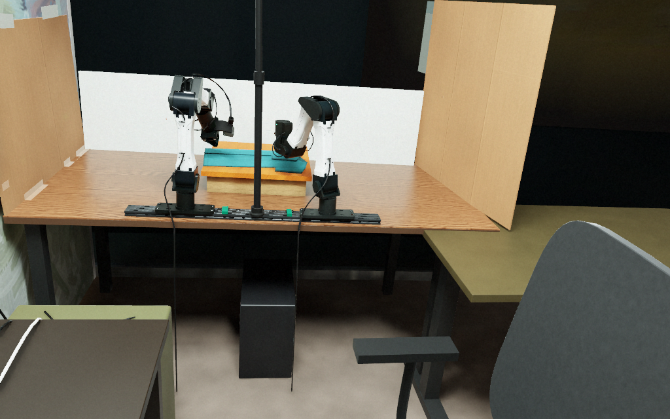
**What depth does the camera see the board at x=220, y=175 at? Answer in feet.**
7 ft

**between the spot at pixel x=220, y=381 and the spot at pixel x=161, y=415 which is further from camera**
the spot at pixel x=220, y=381

**Which lies at the greater depth: the spot at pixel x=506, y=311 or the spot at pixel x=449, y=157?**
the spot at pixel x=506, y=311

**From the camera, how far is the spot at pixel x=479, y=190? Answer in feet.**
7 ft

**How much deeper does the spot at pixel x=201, y=294 sit in the image than the spot at pixel x=110, y=317? Answer in feet.**
4 ft

